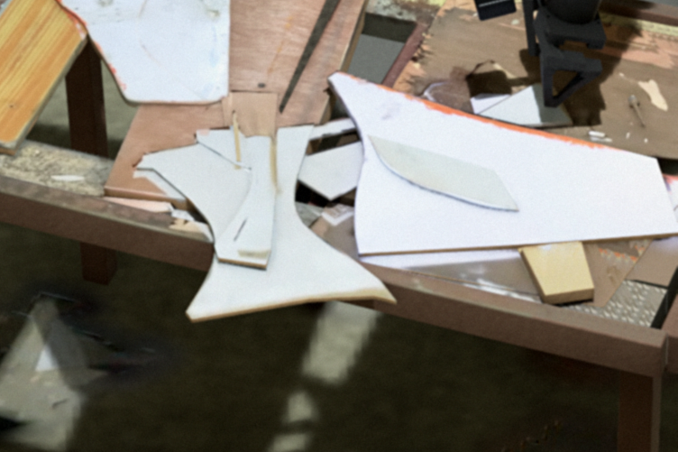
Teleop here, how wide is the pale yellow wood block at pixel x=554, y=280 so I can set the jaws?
Maybe 0.06 metres.
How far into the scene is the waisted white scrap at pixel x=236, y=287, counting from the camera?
Maybe 3.84 metres.
